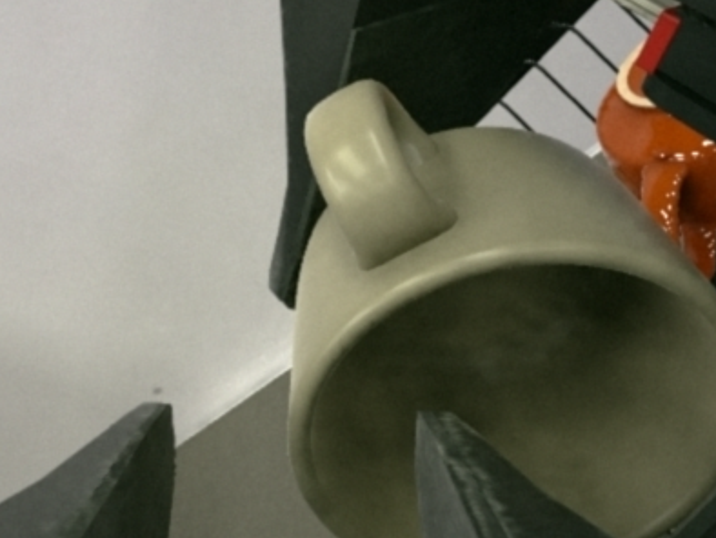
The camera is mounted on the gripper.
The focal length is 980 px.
<question>Which of the spot at pixel (269, 397) and the spot at pixel (662, 149) is at the greater distance from the camera?</question>
<answer>the spot at pixel (269, 397)</answer>
<question>Give me the range from the camera to the spot at pixel (571, 389).</question>
<answer>7.4 inches</answer>
<question>Can you tell me whether the spot at pixel (422, 248) or the spot at pixel (680, 437) is closer to the camera?</question>
<answer>the spot at pixel (422, 248)</answer>
<question>I want to know how far the spot at pixel (491, 491) is from the camera.</question>
<answer>4.2 inches</answer>
<question>Estimate, in the real 3D scene, the distance from the spot at pixel (680, 437) to the spot at pixel (422, 248).</question>
<answer>2.4 inches</answer>
